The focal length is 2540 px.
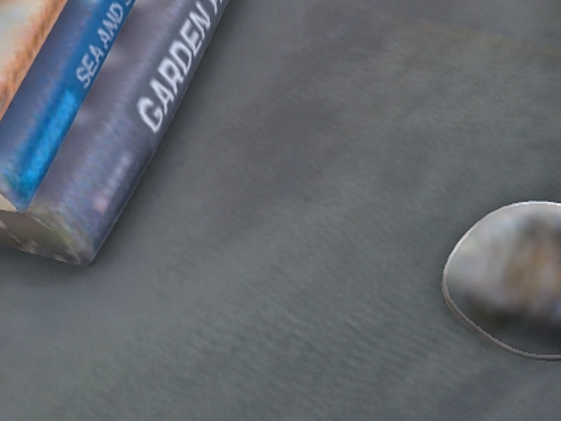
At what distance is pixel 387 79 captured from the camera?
89.8 cm

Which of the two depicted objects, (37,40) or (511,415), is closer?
(511,415)

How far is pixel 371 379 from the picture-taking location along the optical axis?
813 mm

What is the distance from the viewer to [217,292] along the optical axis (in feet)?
2.761

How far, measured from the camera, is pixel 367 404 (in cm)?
80.6

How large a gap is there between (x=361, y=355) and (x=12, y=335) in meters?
0.116

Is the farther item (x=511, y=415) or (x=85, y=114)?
(x=85, y=114)

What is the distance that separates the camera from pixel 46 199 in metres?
0.839

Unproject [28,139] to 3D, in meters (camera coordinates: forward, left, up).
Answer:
(0.839, 0.083, 0.024)

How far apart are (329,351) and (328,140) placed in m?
0.092

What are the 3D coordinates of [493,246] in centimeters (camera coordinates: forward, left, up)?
(83.6, -7.0, -1.2)

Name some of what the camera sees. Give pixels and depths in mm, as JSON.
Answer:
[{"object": "blurry multicoloured disc", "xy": [500, 271], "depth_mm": 829}]

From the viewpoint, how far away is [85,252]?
846mm

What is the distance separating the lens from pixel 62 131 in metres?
0.852

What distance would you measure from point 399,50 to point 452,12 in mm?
26

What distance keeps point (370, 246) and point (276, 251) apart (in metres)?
0.031

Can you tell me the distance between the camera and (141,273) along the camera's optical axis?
84.9 cm
